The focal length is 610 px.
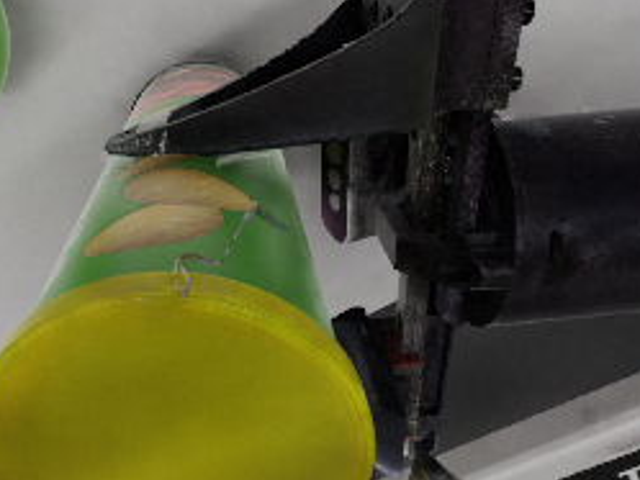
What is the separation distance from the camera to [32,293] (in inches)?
11.96

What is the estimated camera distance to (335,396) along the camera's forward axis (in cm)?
9.8

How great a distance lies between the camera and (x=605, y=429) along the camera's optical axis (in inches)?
11.36

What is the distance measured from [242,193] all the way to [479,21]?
0.193 feet

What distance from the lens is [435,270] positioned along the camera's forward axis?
0.166 meters

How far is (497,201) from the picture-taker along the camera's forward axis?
17.0cm

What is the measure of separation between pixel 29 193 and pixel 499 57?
0.226 m

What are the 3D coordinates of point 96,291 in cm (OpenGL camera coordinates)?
(-3.3, -0.8, -8.7)

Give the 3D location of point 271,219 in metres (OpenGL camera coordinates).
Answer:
(-0.011, 0.004, -0.134)

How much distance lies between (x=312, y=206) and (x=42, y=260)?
0.140m

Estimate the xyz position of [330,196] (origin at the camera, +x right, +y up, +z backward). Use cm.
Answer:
(0.2, 1.6, -26.4)

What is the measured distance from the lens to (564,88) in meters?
0.302

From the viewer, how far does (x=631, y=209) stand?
0.160 meters

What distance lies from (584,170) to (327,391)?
9.6 cm

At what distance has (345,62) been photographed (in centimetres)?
13.7

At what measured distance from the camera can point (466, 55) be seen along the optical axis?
142 millimetres
